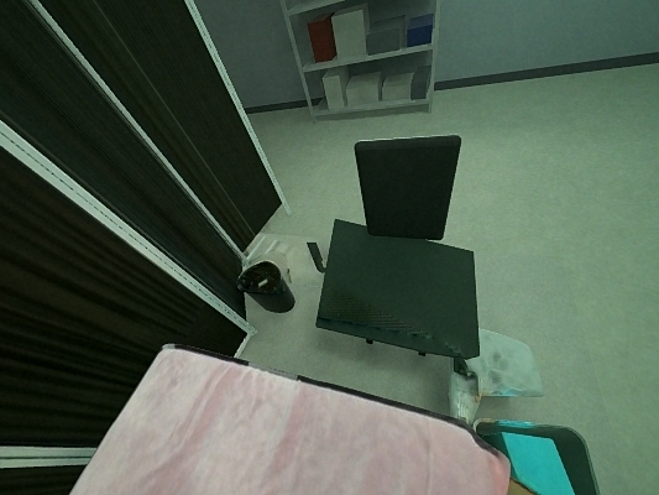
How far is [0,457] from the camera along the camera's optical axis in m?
0.59

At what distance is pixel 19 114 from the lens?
0.55 m

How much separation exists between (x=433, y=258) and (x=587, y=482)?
2.116 ft

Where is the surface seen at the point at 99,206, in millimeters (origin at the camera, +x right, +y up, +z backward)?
(-615, 112, -663)

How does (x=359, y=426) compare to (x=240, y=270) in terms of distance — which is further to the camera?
(x=240, y=270)

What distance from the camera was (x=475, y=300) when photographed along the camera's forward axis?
2.681 ft

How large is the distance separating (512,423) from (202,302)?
1101mm

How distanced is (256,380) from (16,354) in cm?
59.7

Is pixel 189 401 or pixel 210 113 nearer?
pixel 189 401

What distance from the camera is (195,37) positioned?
108.7 cm

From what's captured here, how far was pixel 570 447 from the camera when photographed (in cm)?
64.8

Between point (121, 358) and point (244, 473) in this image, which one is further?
point (121, 358)

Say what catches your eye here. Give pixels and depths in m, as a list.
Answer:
- office chair [408,189]: 0.836 m
- black waste bin [262,282]: 1.355 m

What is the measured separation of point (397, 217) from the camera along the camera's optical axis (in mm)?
948

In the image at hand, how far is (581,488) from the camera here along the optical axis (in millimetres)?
598

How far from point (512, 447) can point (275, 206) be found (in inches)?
65.00

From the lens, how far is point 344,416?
44.6cm

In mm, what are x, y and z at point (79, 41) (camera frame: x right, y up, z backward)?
(-838, 693, -830)
